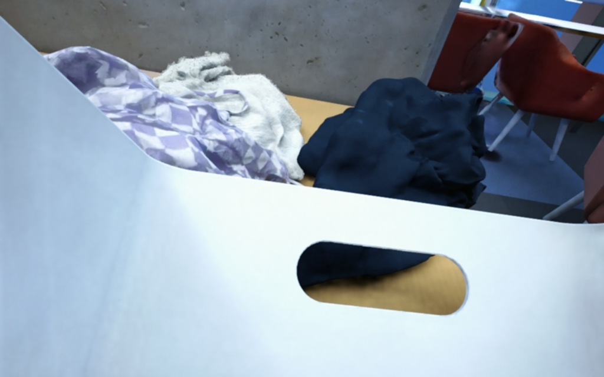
farther one between the spot at (469, 274) and the spot at (288, 121): the spot at (288, 121)
farther one between the spot at (19, 7) and the spot at (407, 271): the spot at (19, 7)
farther one between the spot at (341, 128) and the spot at (512, 238): the spot at (341, 128)
